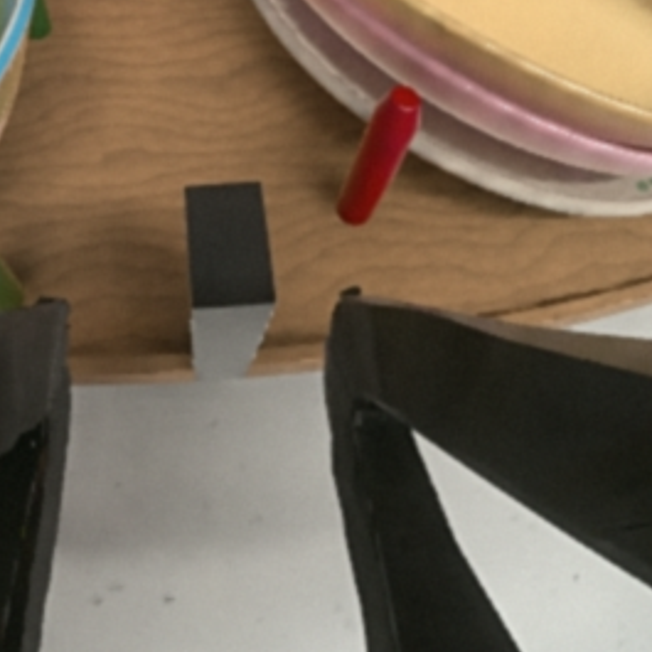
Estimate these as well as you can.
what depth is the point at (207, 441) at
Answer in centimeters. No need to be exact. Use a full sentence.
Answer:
Measured from the camera, the point at (207, 441) is 15 cm away.
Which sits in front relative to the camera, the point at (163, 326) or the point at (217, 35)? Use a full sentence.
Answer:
From the camera's viewpoint, the closer of the point at (163, 326) and the point at (217, 35) is the point at (163, 326).
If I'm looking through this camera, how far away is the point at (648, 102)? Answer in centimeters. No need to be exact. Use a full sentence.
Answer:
Relative to the camera, the point at (648, 102) sits at a depth of 14 cm.
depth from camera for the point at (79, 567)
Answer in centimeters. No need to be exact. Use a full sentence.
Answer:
The point at (79, 567) sits 14 cm from the camera.
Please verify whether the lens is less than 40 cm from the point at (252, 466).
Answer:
Yes.
